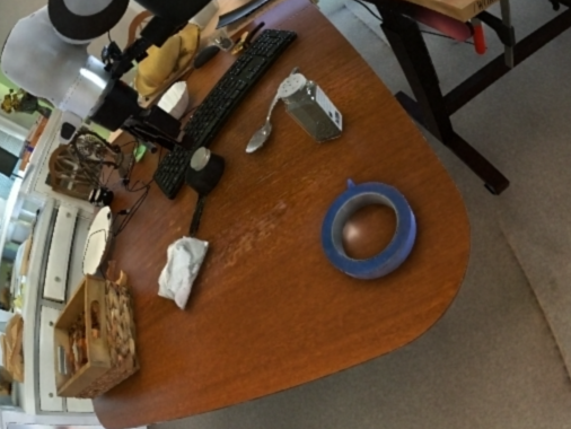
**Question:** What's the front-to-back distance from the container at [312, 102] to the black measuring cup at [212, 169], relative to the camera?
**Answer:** 183 millimetres

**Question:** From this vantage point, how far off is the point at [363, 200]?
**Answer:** 360 millimetres

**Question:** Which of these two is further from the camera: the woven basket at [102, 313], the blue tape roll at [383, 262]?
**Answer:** the woven basket

